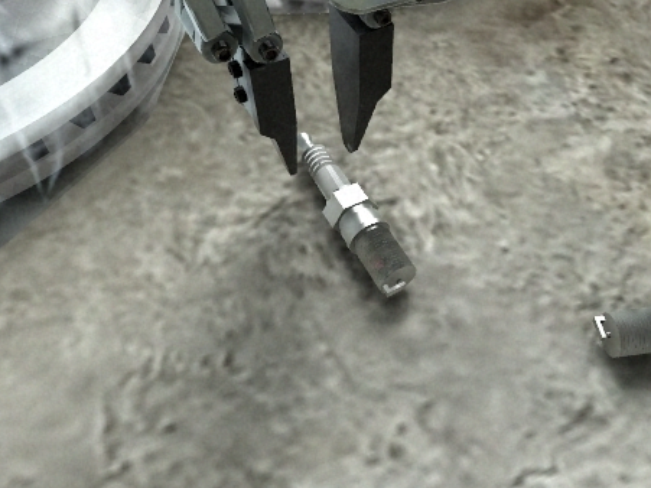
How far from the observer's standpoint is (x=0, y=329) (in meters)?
0.212

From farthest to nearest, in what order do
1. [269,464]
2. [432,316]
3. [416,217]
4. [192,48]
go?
1. [192,48]
2. [416,217]
3. [432,316]
4. [269,464]

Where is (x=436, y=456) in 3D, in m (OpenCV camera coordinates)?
(0.032, 0.060, 0.180)

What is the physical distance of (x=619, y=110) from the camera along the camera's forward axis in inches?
10.00

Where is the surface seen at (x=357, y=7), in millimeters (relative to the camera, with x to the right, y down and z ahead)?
(5, -37, 95)

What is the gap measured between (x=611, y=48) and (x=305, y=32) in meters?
0.147

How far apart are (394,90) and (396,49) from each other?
28mm

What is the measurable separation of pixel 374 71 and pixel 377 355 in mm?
90

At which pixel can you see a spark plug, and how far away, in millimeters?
(358, 228), 207 millimeters

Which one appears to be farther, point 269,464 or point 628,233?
point 628,233

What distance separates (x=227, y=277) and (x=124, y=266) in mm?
35

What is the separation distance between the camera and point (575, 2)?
11.80 inches

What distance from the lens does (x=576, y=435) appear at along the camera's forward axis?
0.592 ft

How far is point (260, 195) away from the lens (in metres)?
0.237

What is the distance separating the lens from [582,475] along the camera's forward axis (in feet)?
0.572

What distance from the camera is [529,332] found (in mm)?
199

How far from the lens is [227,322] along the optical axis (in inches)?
8.19
